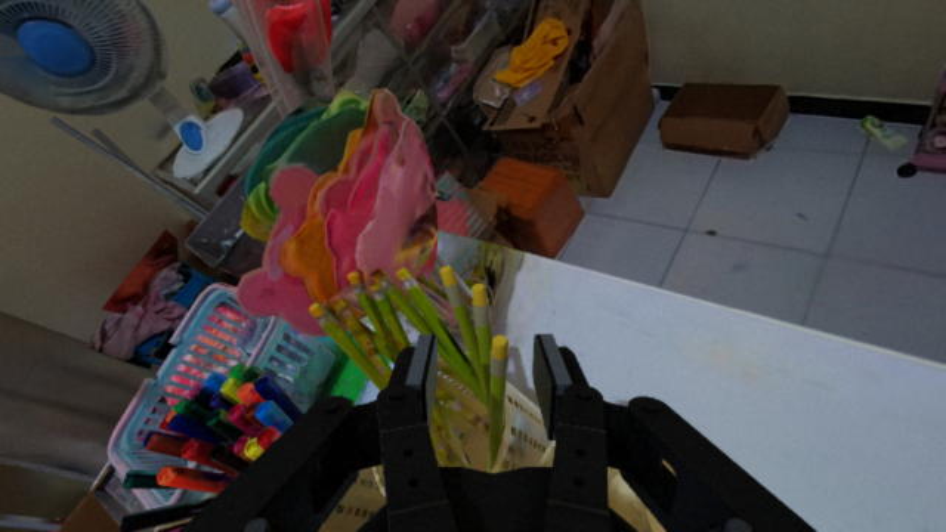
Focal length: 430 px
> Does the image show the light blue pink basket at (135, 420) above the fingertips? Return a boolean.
false
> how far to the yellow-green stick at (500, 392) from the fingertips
approx. 2.3cm
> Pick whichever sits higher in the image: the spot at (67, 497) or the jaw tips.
the jaw tips
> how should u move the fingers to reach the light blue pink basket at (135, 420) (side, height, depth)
left 28.6cm, down 14.8cm and forward 14.9cm
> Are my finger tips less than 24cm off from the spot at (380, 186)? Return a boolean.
true
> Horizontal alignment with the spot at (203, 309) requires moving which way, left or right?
left
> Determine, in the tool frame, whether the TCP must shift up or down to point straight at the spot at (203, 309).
down
